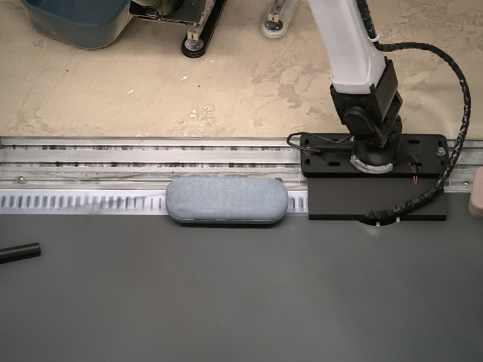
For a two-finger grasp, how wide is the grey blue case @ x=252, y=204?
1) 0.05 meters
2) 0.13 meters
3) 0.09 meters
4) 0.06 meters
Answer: 4) 0.06 meters
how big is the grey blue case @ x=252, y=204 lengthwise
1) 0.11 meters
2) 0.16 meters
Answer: 2) 0.16 meters
